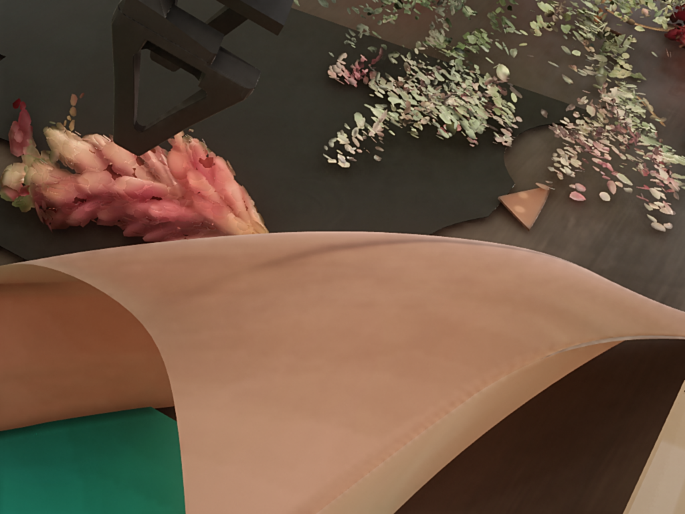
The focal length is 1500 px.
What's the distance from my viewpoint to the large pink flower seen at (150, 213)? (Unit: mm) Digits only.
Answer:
735
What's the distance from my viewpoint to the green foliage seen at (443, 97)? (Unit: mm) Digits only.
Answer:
852
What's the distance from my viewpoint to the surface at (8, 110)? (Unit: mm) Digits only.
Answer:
841
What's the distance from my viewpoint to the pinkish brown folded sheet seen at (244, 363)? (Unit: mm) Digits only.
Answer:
515
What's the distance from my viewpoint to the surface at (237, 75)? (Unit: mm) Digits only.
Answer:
649
